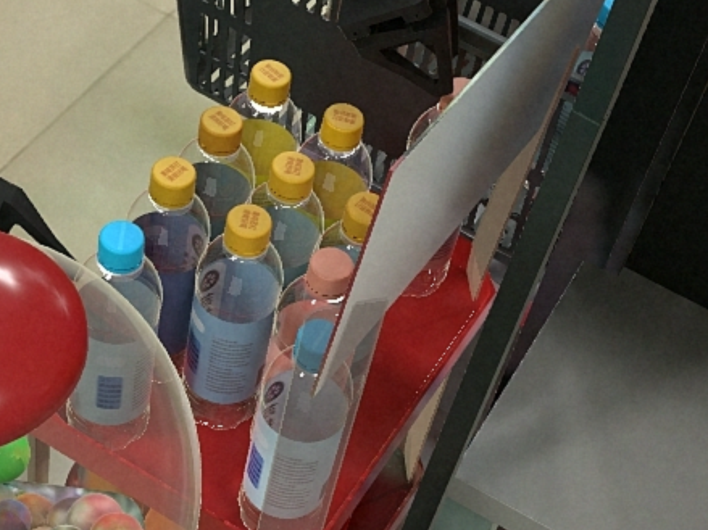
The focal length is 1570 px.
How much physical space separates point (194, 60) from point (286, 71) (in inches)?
10.85

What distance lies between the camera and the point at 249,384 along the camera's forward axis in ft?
3.73

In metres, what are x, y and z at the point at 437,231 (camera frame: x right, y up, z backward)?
(0.054, 0.022, -1.005)

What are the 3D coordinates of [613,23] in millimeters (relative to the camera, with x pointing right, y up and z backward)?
(129, 120, -778)

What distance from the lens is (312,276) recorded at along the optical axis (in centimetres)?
101.9

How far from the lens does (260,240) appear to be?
1.03m

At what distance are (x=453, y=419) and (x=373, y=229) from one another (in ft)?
0.69

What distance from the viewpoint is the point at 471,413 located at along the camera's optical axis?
3.217 feet

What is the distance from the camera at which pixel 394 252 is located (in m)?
0.91

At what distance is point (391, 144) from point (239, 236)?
0.33 metres

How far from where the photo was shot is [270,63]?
1133 mm

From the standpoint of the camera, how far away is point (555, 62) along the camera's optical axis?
1.04 m

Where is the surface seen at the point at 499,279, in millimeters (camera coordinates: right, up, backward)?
(124, -12, -1340)

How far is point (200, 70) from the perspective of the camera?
1444 mm

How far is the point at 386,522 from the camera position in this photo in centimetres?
147.7
